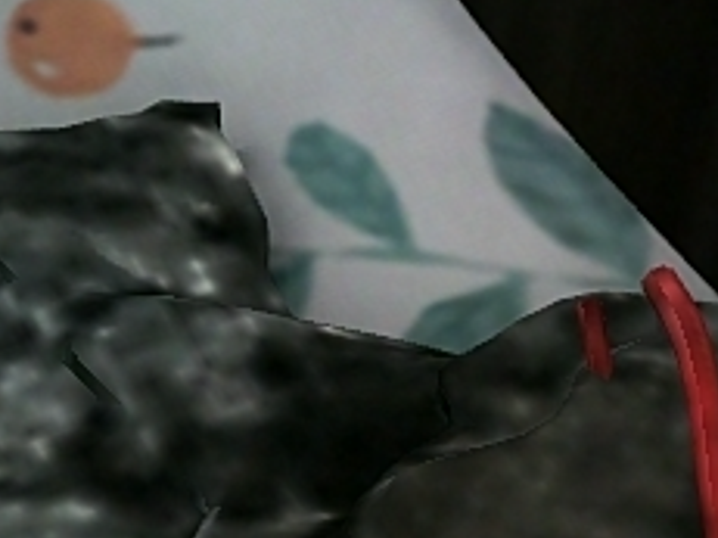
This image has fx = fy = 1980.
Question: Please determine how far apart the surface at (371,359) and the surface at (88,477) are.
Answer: Around 3.6 cm

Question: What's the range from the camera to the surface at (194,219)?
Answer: Around 25.2 cm

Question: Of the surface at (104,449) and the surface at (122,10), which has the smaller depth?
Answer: The surface at (104,449)

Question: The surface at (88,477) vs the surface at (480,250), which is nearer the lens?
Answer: The surface at (88,477)

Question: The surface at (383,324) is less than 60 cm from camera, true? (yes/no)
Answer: Yes

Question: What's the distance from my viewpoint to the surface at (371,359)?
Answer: Around 23.6 cm

